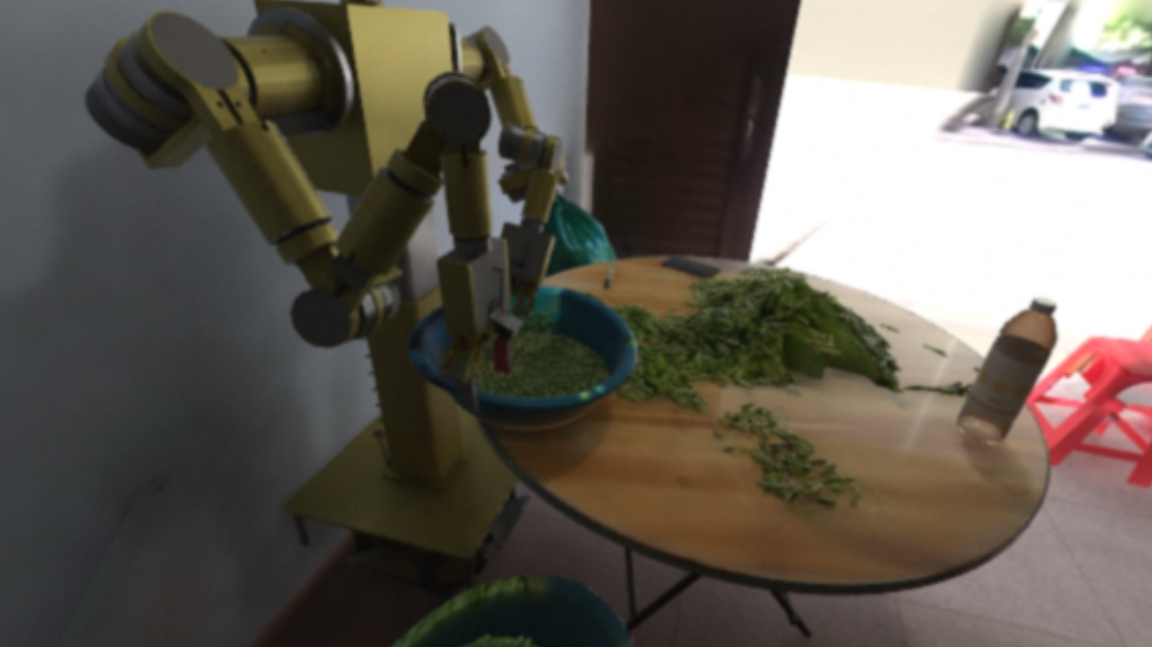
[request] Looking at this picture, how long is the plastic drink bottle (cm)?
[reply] 27.0 centimetres.
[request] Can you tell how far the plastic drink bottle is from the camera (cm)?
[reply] 91.1 centimetres.
